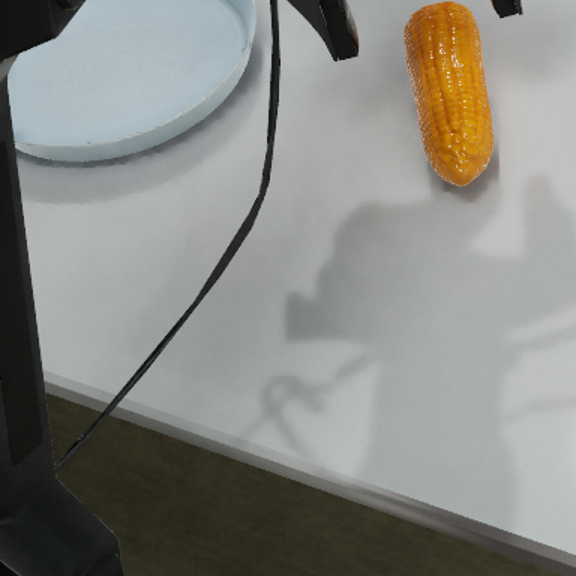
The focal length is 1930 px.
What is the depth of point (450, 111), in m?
1.020
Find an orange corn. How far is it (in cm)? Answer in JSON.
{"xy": [440, 99], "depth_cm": 102.9}
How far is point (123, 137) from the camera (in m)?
1.072
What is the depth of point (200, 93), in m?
1.120
